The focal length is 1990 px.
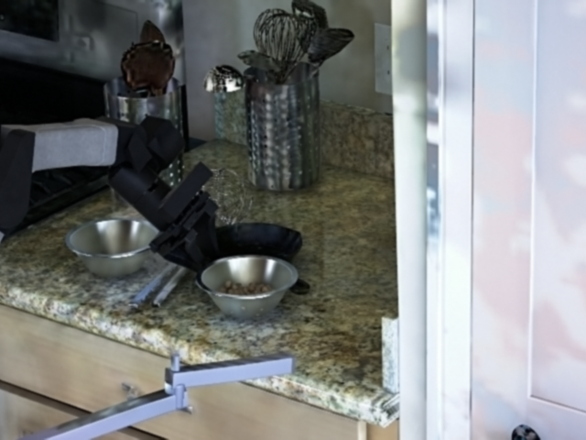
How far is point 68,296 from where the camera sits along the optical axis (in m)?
2.81

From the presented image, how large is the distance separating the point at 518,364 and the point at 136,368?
0.62 meters

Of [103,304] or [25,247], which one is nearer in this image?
[103,304]

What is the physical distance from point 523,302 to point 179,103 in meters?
0.91

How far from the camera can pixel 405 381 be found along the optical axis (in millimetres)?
2505

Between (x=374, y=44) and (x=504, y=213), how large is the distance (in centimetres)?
87.4

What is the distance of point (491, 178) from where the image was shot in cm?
231.0

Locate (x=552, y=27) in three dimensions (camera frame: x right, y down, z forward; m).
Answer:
(0.288, -0.213, 2.201)

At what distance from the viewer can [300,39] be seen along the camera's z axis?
10.242 ft

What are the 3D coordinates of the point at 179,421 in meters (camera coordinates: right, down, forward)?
(-0.156, 0.277, 2.741)

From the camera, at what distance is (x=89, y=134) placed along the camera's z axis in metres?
2.65

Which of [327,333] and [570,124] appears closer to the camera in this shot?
[570,124]

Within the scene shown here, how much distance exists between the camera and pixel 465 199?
2.34 metres

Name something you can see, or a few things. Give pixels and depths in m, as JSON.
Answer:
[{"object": "dish", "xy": [211, 274], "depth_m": 2.772}, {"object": "large wire whisk", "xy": [282, 15], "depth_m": 3.089}, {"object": "wooden spoon", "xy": [142, 68], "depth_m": 3.026}, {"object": "metal turner", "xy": [330, 39], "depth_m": 3.018}, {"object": "silver utensil holder", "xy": [276, 180], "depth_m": 3.139}]

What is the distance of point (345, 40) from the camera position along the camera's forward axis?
9.902ft

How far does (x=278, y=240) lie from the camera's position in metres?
2.93

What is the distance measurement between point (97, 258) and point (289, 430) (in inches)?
16.15

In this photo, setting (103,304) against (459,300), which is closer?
(459,300)
